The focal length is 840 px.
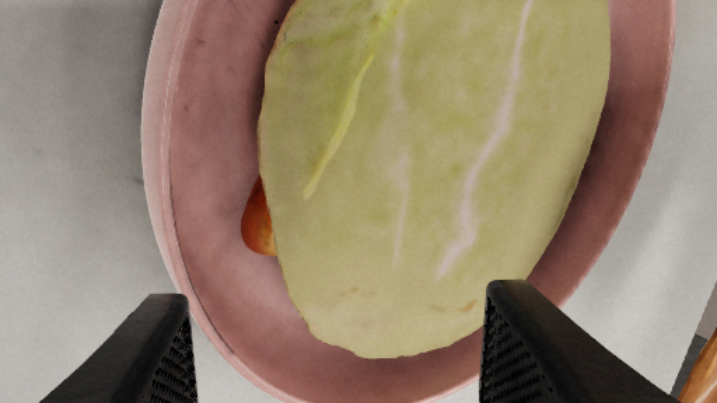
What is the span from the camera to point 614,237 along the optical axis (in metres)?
0.401

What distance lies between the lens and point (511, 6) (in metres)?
0.270

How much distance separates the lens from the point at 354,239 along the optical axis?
0.862 feet

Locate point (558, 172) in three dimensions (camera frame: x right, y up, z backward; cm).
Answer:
(7.5, 1.1, -31.5)

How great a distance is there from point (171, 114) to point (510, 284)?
107 millimetres

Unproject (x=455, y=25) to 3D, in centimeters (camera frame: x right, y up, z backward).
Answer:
(3.0, 5.4, -25.8)

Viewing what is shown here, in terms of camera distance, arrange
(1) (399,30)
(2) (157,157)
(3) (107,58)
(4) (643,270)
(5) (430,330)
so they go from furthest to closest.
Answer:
(4) (643,270) > (5) (430,330) > (1) (399,30) > (3) (107,58) > (2) (157,157)

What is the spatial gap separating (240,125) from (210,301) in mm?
53

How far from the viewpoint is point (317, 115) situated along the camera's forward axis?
239mm

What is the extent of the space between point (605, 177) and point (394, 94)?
0.408 ft

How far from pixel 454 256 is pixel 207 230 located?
91mm

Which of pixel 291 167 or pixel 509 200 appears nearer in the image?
pixel 291 167

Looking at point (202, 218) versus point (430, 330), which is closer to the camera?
point (202, 218)

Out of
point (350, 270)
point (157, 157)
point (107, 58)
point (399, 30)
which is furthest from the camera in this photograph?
point (350, 270)

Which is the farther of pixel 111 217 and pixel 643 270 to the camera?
pixel 643 270

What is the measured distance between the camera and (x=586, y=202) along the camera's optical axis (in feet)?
1.112

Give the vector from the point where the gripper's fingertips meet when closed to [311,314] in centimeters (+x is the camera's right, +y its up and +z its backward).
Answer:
(-1.1, -1.4, -13.6)

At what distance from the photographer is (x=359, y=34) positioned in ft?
0.783

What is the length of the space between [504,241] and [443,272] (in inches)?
1.20

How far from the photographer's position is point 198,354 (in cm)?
27.2

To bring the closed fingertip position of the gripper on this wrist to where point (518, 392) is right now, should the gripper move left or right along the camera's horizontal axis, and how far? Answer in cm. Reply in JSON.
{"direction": "right", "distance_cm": 2.4}

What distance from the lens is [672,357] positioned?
18.95 inches

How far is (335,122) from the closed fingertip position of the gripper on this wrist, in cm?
12.5

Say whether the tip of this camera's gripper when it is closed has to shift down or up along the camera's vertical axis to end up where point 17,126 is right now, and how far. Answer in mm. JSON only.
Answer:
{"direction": "up", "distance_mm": 41}

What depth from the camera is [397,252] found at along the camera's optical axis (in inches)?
10.87

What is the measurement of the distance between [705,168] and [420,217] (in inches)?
8.75

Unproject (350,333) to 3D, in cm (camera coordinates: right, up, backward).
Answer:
(-0.3, -4.4, -27.6)
